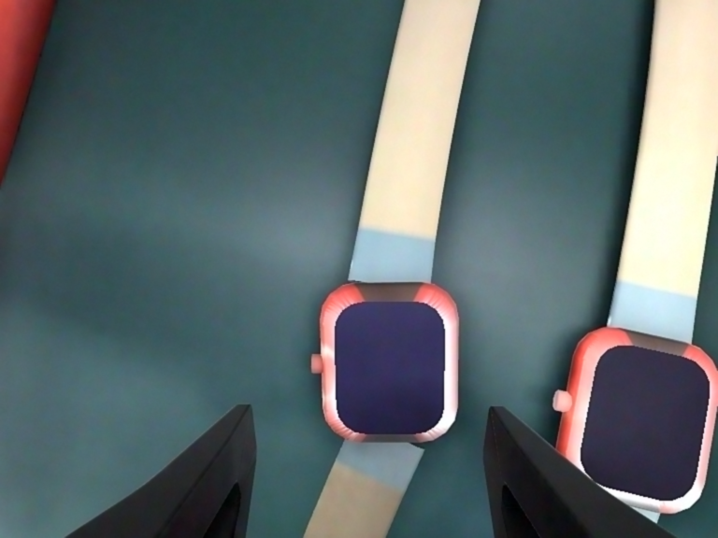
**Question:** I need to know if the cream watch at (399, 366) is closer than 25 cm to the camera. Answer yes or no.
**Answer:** yes

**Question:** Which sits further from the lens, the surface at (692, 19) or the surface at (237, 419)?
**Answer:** the surface at (692, 19)

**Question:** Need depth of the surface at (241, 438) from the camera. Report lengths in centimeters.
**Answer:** 9.8 cm

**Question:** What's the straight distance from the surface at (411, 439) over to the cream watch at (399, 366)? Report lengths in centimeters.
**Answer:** 2.0 cm

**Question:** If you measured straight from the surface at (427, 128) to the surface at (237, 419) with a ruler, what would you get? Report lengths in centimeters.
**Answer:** 9.2 cm

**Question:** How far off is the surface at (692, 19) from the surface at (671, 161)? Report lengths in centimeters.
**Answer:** 3.9 cm

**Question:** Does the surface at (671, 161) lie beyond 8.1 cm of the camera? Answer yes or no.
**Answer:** yes

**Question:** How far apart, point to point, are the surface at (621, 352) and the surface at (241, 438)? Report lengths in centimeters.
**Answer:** 9.4 cm

